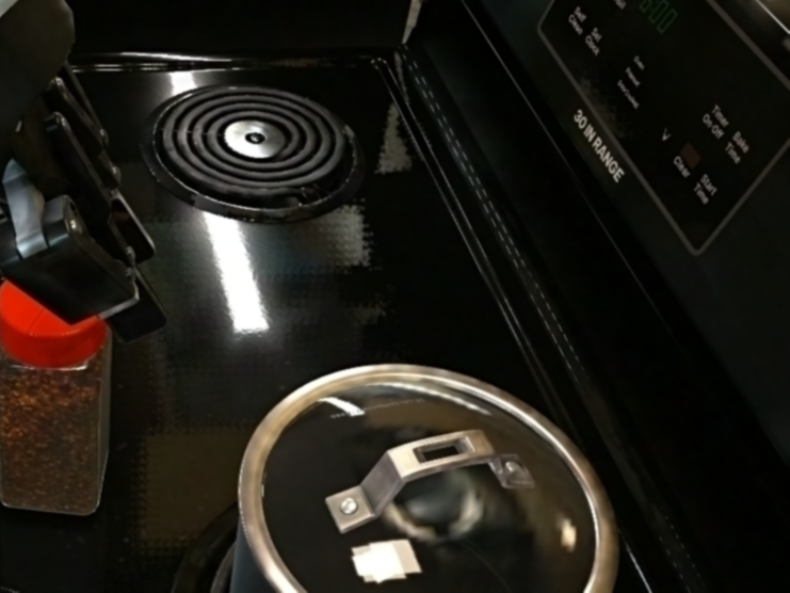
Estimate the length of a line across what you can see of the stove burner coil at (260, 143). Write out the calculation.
True size ~ 14.6 cm
Edge pixels: (162, 129), (343, 156)
Size in the image = sqrt((343 - 162)**2 + (156 - 129)**2) = 183 px
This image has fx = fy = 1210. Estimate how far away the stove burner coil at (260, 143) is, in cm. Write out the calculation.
Depth = focal length * true size / size in the image = 1210 * 14.6 / 183 = 96.5 cm
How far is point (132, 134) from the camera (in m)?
0.977
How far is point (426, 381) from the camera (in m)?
0.623
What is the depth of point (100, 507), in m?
0.698
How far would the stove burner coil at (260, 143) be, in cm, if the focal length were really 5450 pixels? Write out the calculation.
Depth = focal length * true size / size in the image = 5450 * 14.6 / 183 = 434.8 cm
